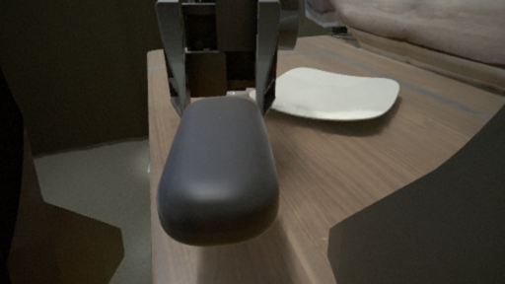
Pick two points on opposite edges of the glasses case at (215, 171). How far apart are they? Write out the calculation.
Physical span: about 6.2 cm
Opposite edges: (162, 171), (277, 171)
Apparent span = 277 - 162 = 115 px
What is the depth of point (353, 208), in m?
0.284
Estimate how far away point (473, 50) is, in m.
0.530
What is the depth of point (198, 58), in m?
0.317
